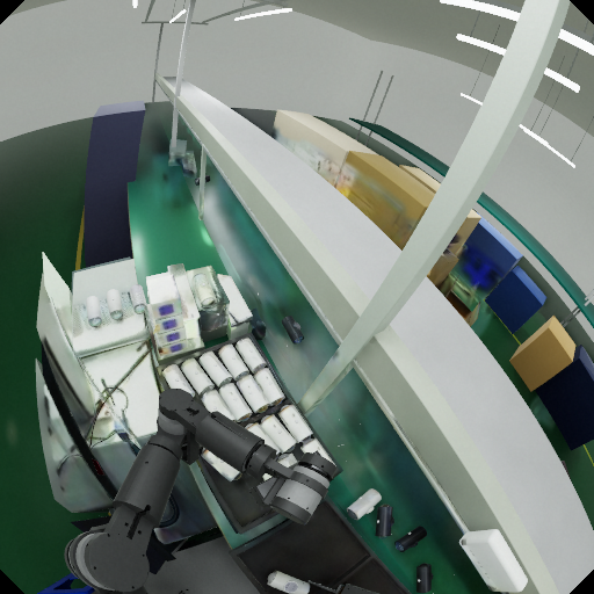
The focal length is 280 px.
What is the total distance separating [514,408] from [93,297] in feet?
4.479

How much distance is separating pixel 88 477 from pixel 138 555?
0.550 metres

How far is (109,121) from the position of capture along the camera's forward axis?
3.812 feet

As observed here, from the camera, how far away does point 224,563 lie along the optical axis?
704 mm

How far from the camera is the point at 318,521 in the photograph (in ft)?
2.050

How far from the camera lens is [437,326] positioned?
2.154ft

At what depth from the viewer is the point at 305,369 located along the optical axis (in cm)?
98.6

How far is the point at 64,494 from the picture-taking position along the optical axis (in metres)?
0.451

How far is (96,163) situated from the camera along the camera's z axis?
130.5 cm

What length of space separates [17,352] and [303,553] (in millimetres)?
2098

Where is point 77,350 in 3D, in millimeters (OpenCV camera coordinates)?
(-744, 183, 721)

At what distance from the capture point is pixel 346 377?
1.003 metres

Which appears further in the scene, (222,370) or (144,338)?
(144,338)

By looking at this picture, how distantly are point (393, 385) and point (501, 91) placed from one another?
0.471 metres

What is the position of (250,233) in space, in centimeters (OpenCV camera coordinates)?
(-25.0, -33.7, 143.8)

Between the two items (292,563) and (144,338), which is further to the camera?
(144,338)

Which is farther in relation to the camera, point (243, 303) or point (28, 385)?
point (28, 385)
